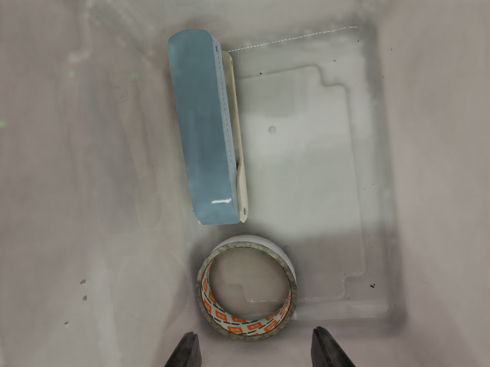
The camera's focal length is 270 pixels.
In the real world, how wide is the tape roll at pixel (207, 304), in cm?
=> Looks like 8.8 centimetres.
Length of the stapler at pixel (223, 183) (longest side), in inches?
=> Approximately 5.5 inches.
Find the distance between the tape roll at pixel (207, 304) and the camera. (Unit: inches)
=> It's roughly 9.7 inches from the lens.
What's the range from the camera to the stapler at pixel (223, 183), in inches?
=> Around 7.8 inches.
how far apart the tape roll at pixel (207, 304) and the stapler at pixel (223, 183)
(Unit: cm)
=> About 12.2 centimetres, straight-line.
